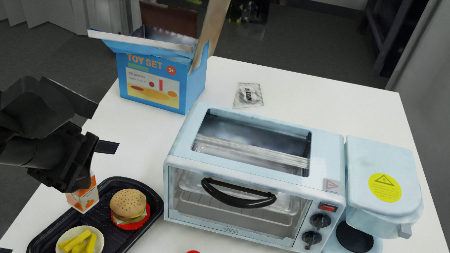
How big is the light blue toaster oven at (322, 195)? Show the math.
Real size ≈ 43.9 cm
Edges: (165, 158), (418, 219)
Size in the image = √((418 - 165)² + (219 - 158)²) = 260 px
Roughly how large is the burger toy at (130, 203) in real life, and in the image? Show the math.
Real size ≈ 8.0 cm
Edges: (130, 188), (130, 229)
Size in the image = 229 - 188 = 41 px
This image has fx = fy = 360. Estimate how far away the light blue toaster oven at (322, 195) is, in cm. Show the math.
Distance = focal length · real size / size in the image = 360 · 43.9 / 260 = 60.8 cm
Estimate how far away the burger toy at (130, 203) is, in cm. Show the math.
Distance = focal length · real size / size in the image = 360 · 8.0 / 41 = 70.2 cm
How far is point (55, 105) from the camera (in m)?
0.455
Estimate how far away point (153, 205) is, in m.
0.777
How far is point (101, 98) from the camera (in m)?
2.252
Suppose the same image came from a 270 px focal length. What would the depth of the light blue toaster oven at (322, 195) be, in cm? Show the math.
Distance = focal length · real size / size in the image = 270 · 43.9 / 260 = 45.6 cm
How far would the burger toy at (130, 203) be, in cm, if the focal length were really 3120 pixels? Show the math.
Distance = focal length · real size / size in the image = 3120 · 8.0 / 41 = 608.8 cm
